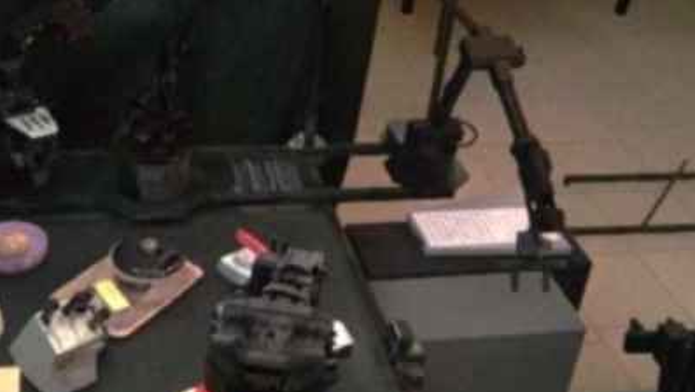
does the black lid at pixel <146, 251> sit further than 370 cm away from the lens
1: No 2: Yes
1
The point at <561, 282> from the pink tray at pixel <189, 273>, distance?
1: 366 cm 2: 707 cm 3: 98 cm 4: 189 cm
3
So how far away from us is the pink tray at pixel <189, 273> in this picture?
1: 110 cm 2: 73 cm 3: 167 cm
3
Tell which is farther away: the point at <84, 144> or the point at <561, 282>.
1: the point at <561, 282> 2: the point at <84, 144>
1
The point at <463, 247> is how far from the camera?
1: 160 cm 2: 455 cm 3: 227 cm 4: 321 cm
3
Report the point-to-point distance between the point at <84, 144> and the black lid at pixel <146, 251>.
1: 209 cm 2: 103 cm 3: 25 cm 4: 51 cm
4
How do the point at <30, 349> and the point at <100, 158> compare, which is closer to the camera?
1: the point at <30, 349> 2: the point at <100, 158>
1
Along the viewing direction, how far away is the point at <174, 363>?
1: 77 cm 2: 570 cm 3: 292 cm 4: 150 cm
4
